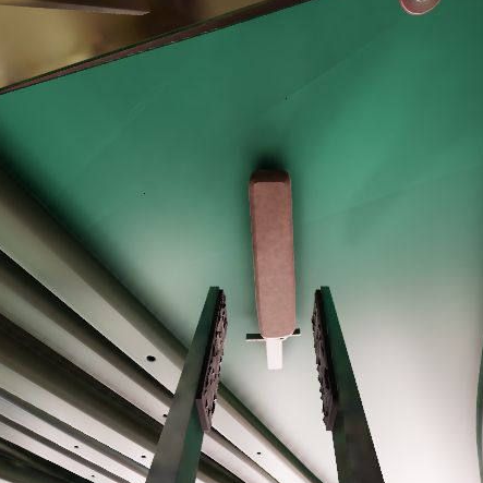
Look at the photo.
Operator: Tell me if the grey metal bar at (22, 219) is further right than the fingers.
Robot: no
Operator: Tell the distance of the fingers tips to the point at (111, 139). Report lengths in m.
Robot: ~0.099 metres
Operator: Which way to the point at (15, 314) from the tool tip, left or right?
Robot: left
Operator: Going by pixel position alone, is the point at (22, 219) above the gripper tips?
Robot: yes
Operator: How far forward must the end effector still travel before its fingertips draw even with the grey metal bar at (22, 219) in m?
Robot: ~0.014 metres
